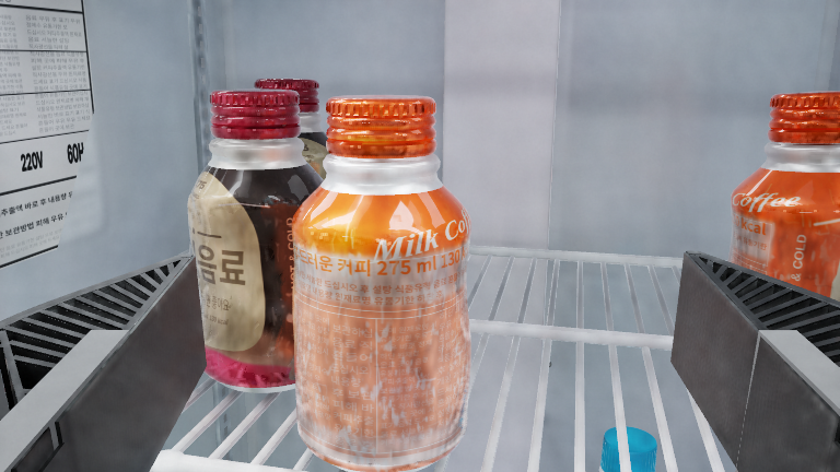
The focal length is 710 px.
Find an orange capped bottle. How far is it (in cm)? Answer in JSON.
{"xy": [404, 375], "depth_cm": 23.8}
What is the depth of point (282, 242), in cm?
29.2
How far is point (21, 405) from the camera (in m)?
0.091
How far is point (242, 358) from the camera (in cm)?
30.1
